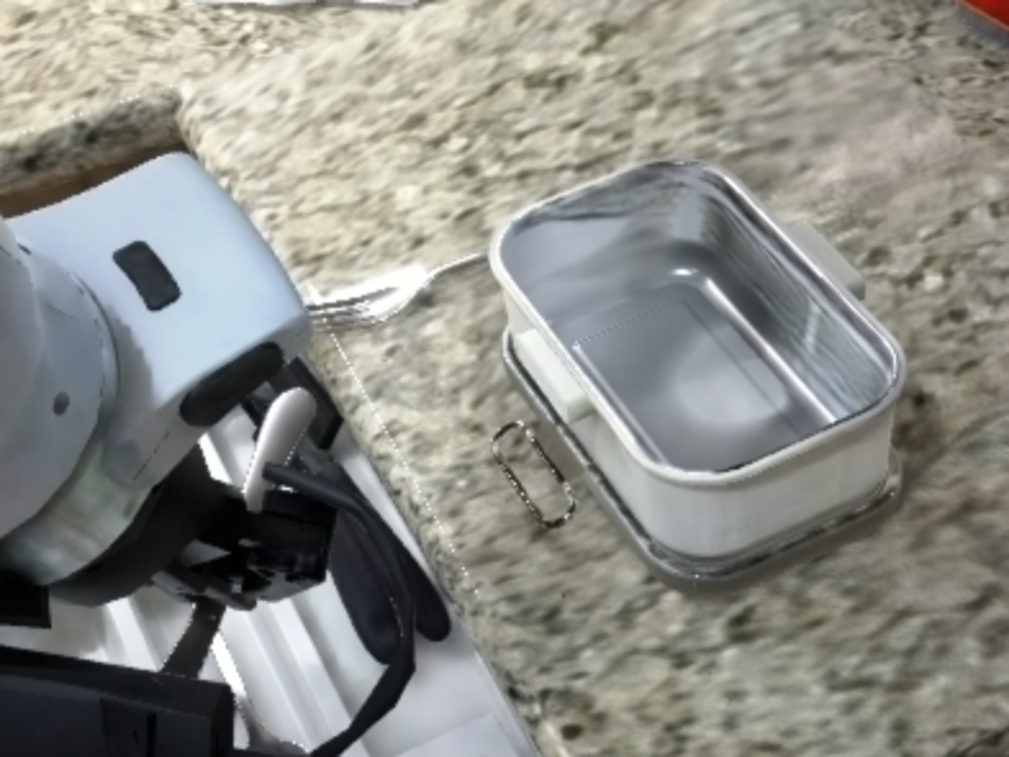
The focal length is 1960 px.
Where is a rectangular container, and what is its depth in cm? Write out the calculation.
Position in the image: (697, 391)
Edges: (577, 436), (836, 251)
Size in pixels = sqrt((836 - 577)^2 + (436 - 251)^2) = 318 px
Actual size: about 13.5 cm
Depth = focal length * actual size / size in pixels = 1960 * 13.5 / 318 = 83.2 cm
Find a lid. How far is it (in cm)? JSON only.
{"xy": [566, 450], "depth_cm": 83.6}
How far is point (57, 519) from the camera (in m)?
0.493
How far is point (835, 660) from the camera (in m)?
0.770
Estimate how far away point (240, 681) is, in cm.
91.2
